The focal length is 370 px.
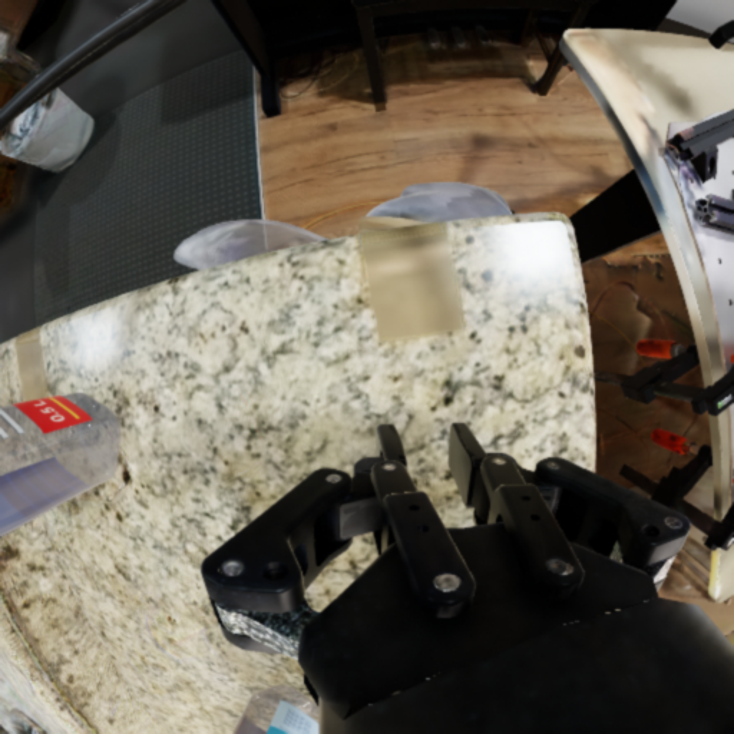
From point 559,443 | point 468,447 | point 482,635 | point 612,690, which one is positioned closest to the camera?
point 612,690

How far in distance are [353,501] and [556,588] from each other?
0.068 meters

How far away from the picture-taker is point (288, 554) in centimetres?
7.8

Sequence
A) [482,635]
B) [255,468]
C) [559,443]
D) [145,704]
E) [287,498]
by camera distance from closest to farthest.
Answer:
[482,635], [287,498], [559,443], [255,468], [145,704]

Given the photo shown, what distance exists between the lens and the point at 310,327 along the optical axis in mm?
206

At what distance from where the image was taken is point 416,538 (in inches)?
3.09

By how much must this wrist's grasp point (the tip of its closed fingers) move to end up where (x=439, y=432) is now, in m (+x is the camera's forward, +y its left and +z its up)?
(0.034, -0.015, -0.001)

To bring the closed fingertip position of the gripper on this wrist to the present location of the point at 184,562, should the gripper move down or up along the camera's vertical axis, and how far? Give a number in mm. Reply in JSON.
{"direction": "down", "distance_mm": 112}

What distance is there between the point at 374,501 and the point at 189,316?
16.8 cm

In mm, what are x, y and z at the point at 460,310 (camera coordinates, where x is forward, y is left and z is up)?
(195, -50, 30)

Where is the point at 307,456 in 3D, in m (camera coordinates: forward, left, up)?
(0.212, 0.035, -0.052)

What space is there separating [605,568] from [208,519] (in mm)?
235

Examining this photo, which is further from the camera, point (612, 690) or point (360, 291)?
point (360, 291)

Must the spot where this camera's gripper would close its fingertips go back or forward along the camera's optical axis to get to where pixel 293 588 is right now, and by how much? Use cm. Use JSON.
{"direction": "back", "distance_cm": 9.9}

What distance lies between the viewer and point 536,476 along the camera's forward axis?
0.392 ft

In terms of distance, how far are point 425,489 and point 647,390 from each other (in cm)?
28.8

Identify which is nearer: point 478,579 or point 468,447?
point 478,579

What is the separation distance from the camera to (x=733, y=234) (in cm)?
21.6

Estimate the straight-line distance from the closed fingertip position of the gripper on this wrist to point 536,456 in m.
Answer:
0.080

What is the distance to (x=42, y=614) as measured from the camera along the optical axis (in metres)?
0.209

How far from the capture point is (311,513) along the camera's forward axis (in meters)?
0.096

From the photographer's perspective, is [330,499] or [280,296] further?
[280,296]

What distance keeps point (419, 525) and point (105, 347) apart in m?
0.253

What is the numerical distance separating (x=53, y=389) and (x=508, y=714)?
0.350 meters

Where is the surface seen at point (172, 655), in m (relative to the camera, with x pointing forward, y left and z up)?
(0.249, 0.187, -0.278)

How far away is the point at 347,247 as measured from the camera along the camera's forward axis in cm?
19.9

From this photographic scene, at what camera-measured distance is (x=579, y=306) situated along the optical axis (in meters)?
0.186
